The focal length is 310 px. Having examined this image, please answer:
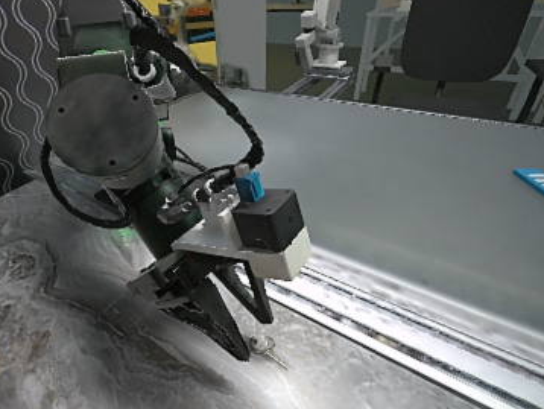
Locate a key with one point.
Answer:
(256, 350)

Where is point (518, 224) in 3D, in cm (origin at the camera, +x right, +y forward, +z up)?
(30.1, 43.8, -2.0)

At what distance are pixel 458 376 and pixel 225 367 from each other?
193 millimetres

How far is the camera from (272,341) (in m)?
0.30

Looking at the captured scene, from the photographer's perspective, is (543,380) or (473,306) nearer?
(543,380)

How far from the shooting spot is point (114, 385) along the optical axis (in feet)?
0.83

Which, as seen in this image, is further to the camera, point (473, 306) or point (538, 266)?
point (538, 266)

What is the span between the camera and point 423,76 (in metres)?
1.64

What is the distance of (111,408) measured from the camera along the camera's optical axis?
24.2cm

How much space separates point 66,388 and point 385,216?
15.70 inches

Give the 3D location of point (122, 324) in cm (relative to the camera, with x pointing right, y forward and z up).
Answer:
(-15.2, 29.5, -11.8)

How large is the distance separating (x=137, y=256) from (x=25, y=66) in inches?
15.76

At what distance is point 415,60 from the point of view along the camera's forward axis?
1615 millimetres

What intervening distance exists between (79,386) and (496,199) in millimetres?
545

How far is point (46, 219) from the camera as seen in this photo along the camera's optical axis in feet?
1.34

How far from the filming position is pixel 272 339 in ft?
0.95

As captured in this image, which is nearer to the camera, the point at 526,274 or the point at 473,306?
the point at 473,306

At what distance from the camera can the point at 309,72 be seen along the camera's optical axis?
994 millimetres
